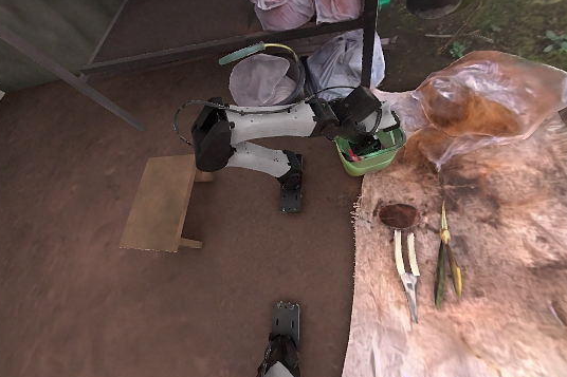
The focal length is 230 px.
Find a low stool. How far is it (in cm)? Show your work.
Pixel: (149, 221)
Opposite edges: (159, 250), (177, 155)
Apparent size = √((177 - 159)² + (250 - 155)²) = 97 px
Actual size ≈ 29.9 cm
Distance = focal length · actual size / apparent size = 230 · 29.9 / 97 = 70.9 cm
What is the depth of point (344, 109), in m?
0.506
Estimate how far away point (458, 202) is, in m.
0.599
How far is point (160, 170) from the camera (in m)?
0.776
